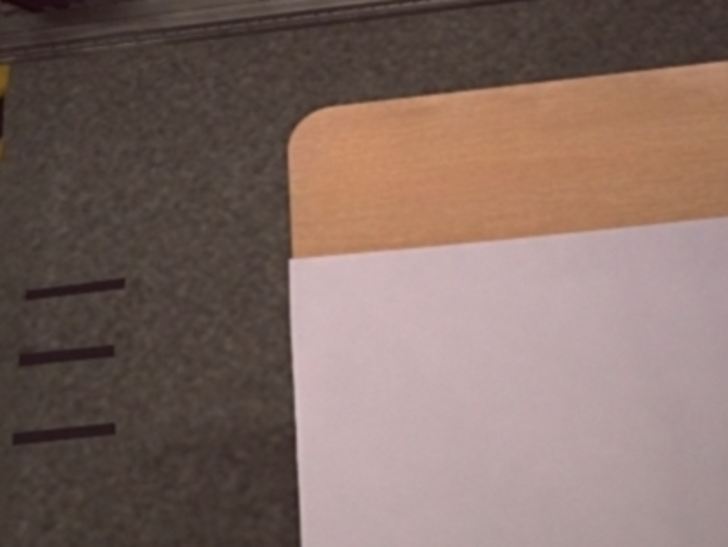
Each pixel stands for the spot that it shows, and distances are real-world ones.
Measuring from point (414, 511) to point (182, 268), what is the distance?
794mm

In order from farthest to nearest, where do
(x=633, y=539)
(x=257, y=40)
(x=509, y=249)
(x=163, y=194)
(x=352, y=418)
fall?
(x=257, y=40), (x=163, y=194), (x=509, y=249), (x=352, y=418), (x=633, y=539)

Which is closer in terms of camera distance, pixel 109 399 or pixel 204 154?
pixel 109 399

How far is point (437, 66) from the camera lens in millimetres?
1232

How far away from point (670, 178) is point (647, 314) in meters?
0.087

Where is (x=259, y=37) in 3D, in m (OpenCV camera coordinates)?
(-0.144, -0.325, 1.277)

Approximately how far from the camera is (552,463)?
0.394 meters

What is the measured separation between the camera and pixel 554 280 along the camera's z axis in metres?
0.427

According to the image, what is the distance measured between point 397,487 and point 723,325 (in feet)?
0.510

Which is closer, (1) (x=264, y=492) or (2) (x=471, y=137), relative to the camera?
(2) (x=471, y=137)

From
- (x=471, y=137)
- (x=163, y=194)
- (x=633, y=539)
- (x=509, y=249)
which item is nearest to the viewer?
(x=633, y=539)

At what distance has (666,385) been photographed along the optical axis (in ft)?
1.323

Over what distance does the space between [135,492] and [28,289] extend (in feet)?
0.972

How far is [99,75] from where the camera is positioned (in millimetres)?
1273

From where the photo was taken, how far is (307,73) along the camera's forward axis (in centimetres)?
124.4

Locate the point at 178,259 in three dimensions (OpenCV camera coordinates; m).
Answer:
(-0.227, -0.017, 1.144)

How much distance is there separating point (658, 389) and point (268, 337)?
729 millimetres

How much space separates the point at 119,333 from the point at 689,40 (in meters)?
0.804

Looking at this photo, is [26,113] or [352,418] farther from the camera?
[26,113]

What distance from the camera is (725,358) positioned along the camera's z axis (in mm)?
406

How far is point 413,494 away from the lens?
1.289ft

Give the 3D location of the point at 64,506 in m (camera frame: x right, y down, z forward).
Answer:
(-0.328, 0.255, 1.030)

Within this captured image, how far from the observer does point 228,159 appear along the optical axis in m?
1.198
